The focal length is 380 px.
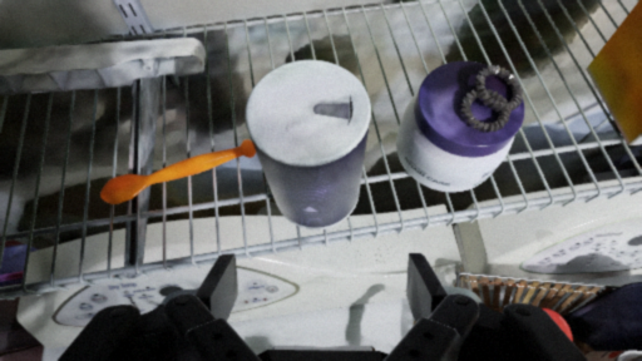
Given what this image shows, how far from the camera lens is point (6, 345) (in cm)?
140.7

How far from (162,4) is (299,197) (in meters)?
0.343

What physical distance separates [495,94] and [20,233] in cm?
45.2

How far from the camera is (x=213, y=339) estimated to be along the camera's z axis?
0.344 feet

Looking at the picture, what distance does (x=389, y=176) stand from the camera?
38.8 centimetres

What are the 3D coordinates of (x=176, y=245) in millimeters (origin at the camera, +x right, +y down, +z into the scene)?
(-196, 87, 516)

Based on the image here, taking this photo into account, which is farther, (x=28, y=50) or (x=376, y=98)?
(x=376, y=98)

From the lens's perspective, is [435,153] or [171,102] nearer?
[435,153]

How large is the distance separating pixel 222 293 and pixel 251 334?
0.508 metres

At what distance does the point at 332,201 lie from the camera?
0.999 feet

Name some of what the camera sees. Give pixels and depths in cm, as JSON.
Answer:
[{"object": "ribbed plastic strip", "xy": [33, 72], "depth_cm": 40.7}, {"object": "canister", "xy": [290, 129], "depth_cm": 25.0}, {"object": "orange plastic utensil", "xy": [122, 188], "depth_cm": 37.6}, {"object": "slatted basket", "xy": [551, 296], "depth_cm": 56.3}, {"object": "white jar", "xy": [423, 169], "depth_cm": 35.5}]

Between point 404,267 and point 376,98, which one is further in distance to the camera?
point 376,98

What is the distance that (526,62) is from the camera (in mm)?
714

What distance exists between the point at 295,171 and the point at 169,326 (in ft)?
0.455

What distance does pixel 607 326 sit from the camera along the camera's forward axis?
554mm

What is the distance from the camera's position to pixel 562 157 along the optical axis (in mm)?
1190

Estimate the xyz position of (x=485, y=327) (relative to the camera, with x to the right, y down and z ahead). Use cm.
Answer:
(5.4, 4.8, 12.5)

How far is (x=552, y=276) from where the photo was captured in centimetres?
62.3
